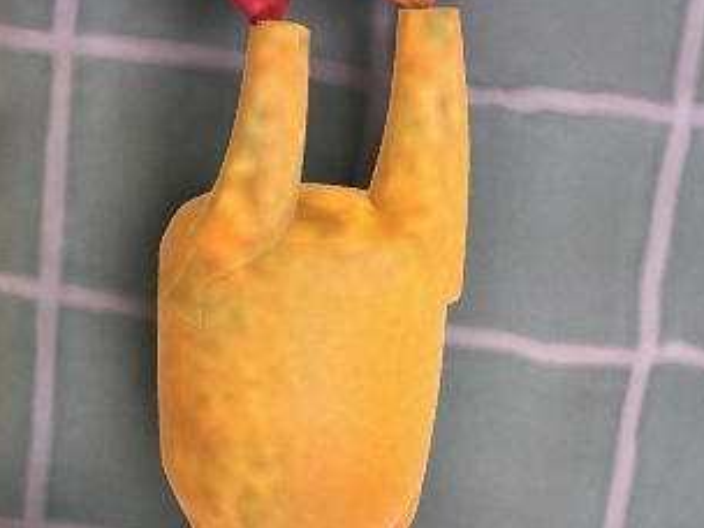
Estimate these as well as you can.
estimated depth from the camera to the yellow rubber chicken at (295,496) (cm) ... 20.4
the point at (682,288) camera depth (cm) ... 23.2
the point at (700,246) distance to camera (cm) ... 23.1
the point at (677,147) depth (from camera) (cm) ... 22.8
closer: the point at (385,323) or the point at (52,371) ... point at (385,323)
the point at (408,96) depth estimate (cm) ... 20.1
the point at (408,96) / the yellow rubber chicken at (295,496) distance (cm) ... 5.8
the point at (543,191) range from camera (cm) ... 22.8
